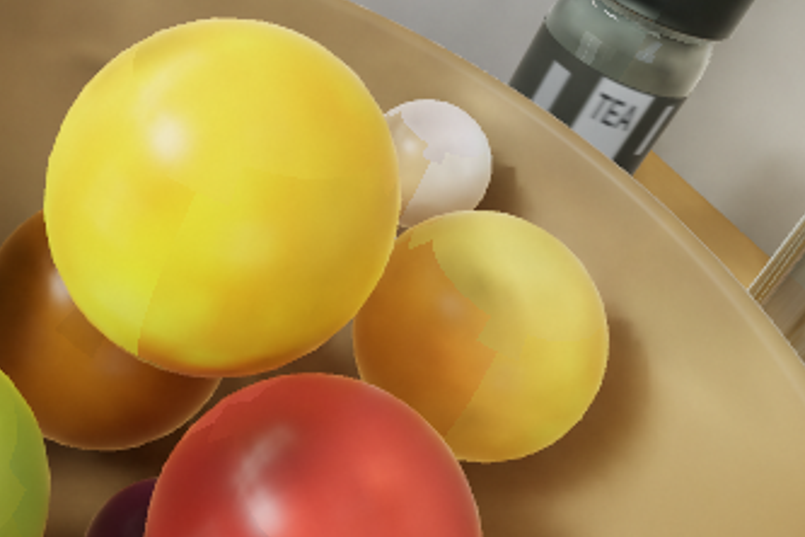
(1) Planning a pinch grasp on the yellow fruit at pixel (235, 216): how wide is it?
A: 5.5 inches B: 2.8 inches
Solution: B
